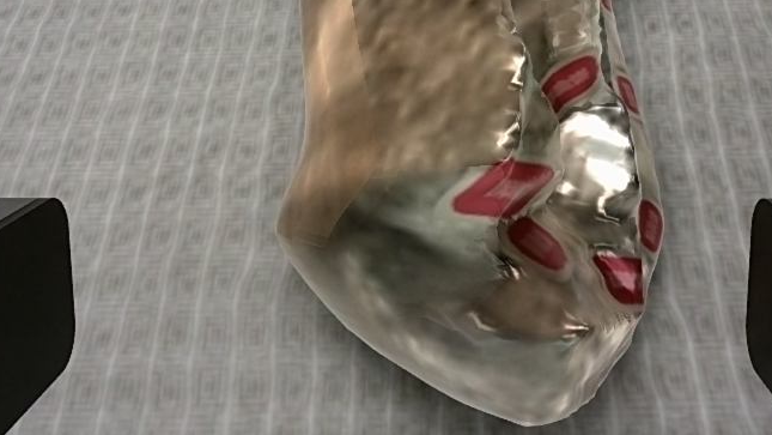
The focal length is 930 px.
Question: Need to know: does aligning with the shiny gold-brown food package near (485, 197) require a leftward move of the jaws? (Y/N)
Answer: N

